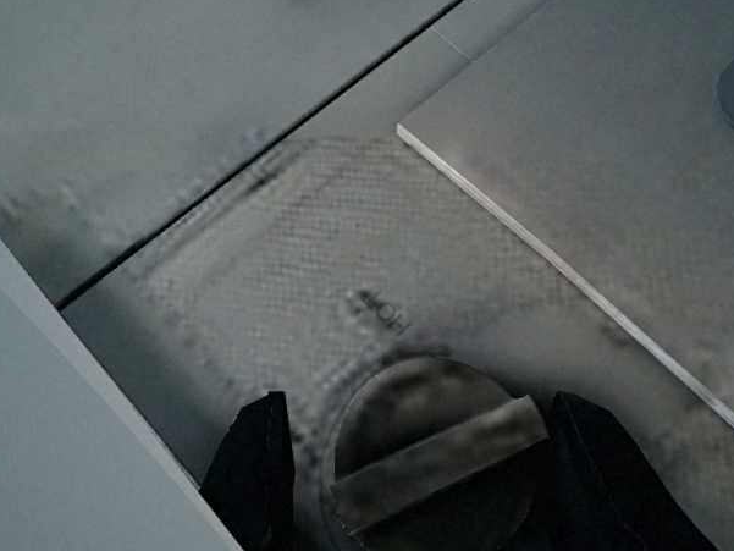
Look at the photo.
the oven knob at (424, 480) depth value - 0.115 metres
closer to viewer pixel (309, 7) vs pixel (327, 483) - pixel (327, 483)
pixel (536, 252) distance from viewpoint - 0.155 metres
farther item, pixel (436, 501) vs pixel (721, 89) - pixel (721, 89)
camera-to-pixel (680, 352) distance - 0.141 metres
